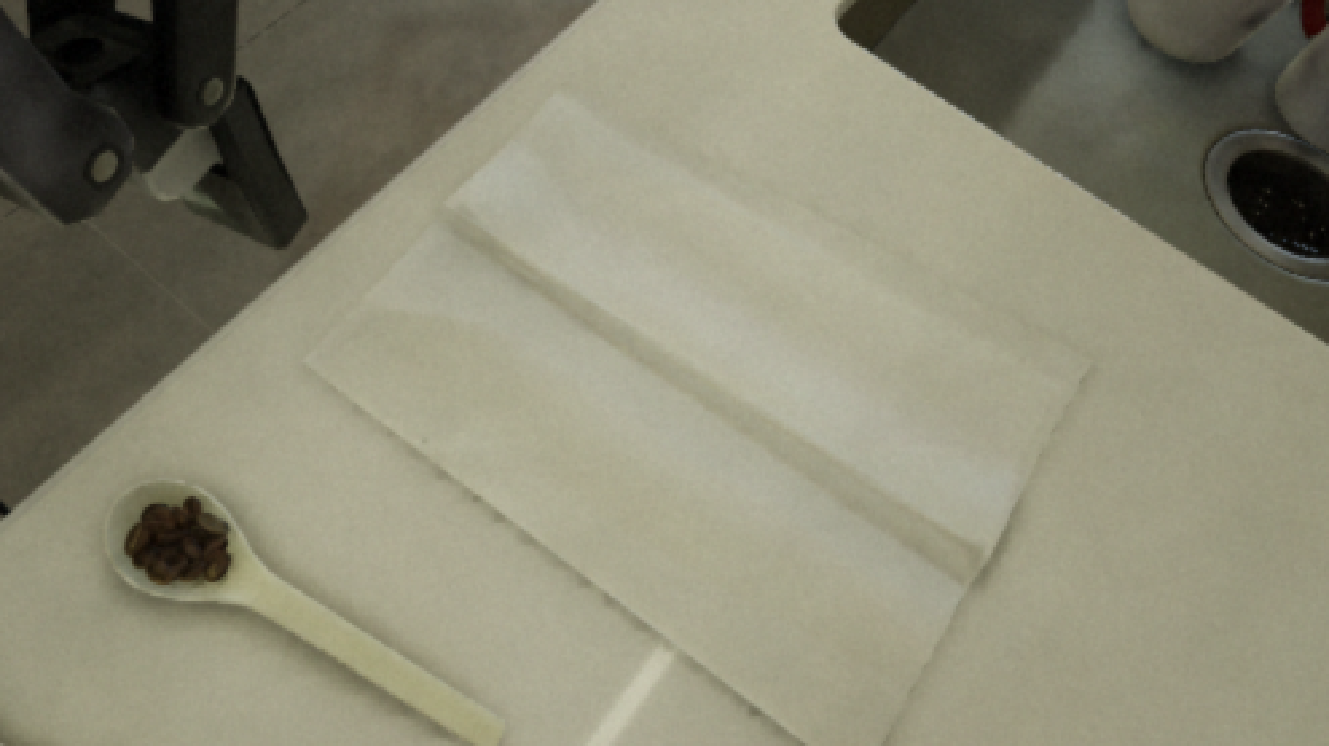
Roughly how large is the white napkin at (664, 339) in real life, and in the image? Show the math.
Real size ≈ 23.8 cm
Edges: (462, 188), (977, 574)
Apparent size = √((977 - 462)² + (574 - 188)²) = 644 px
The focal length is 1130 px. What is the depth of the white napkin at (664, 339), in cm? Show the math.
Depth = focal length × real size / apparent size = 1130 × 23.8 / 644 = 41.8 cm
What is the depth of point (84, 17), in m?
0.148
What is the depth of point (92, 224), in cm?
141.7
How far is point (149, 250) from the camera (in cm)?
140.6
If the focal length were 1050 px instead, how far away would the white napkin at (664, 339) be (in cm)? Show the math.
Depth = focal length × real size / apparent size = 1050 × 23.8 / 644 = 38.8 cm
